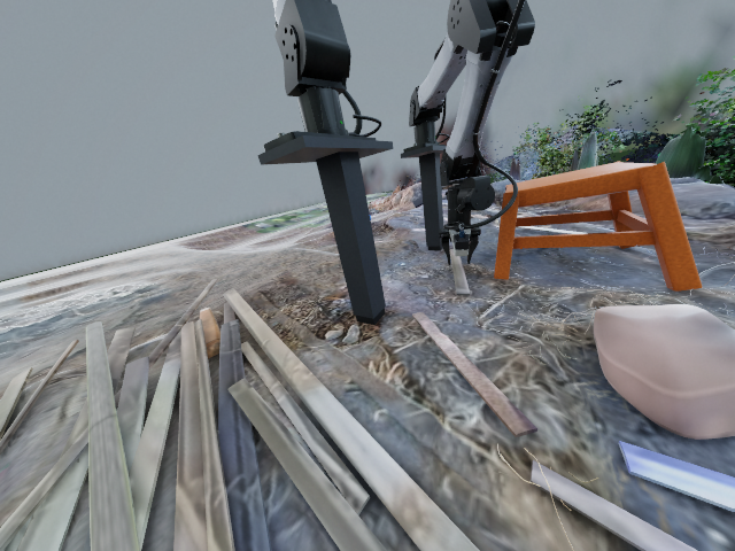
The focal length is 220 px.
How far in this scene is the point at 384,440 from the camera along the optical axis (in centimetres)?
24.5

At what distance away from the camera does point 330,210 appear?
0.39 metres

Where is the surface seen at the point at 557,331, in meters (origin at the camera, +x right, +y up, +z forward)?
(0.294, -0.086, 0.342)

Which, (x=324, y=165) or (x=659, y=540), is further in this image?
(x=324, y=165)

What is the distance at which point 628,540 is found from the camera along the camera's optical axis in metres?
0.15

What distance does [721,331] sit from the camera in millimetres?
239

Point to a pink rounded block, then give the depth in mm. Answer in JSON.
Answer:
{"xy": [663, 380], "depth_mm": 213}

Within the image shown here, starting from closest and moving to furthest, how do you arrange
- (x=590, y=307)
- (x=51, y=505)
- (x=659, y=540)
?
(x=659, y=540) → (x=51, y=505) → (x=590, y=307)

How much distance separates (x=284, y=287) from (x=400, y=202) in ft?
4.17

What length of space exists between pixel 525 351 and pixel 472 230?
13.30 inches

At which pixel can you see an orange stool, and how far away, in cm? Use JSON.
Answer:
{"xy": [655, 192], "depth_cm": 39.0}

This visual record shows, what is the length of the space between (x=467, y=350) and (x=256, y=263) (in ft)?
3.19

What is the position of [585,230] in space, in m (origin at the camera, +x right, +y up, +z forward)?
(0.729, 0.152, 0.739)

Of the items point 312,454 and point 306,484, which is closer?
point 306,484

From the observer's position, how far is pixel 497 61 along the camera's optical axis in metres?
0.36

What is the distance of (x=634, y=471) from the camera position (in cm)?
19.3

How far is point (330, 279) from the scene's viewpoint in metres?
0.70

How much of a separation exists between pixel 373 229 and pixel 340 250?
28.80 inches

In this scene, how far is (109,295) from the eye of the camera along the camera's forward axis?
89.3cm
